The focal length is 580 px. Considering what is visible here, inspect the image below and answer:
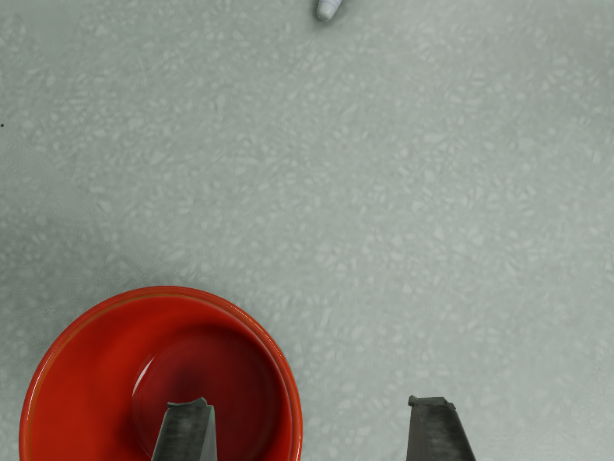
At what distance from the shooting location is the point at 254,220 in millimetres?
278

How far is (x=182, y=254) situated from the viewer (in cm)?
27.6

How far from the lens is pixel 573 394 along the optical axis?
261mm

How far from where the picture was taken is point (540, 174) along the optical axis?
0.919 ft

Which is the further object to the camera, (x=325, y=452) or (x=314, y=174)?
(x=314, y=174)

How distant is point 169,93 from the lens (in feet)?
0.956

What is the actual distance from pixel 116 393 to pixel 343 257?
0.116 m

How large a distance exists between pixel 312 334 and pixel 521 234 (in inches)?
4.26

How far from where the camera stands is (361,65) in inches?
11.51

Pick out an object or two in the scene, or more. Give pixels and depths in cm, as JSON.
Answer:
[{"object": "white marker", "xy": [328, 8], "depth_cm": 28.8}]

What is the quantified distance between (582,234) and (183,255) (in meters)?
0.188

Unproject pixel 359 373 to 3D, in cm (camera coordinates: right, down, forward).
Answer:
(2.4, 6.5, 26.4)

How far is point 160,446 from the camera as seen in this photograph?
9.4cm

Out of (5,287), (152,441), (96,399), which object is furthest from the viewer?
(5,287)

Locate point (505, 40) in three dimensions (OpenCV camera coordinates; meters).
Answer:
(0.100, -0.095, 0.293)

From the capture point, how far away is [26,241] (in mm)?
279

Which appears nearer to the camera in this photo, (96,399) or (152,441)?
(96,399)

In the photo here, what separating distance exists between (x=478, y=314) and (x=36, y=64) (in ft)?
0.828
